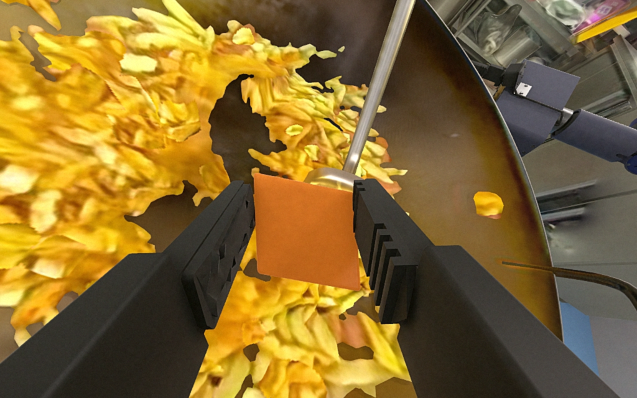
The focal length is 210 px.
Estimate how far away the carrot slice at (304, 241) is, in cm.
6.7
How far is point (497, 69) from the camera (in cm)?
37.0
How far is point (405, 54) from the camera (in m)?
0.294
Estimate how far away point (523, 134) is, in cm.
31.4
